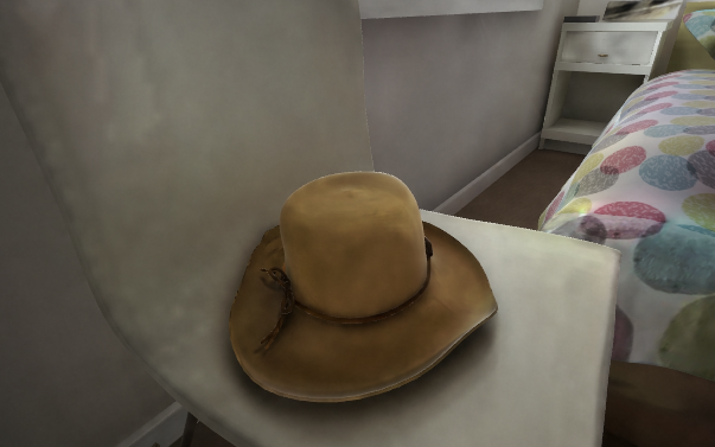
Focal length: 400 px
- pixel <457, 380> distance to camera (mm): 361
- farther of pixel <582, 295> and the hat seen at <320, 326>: pixel <582, 295>
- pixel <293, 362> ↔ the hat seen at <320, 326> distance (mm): 41
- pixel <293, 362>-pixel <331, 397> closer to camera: pixel <331, 397>
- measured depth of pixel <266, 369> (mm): 370
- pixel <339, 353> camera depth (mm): 362
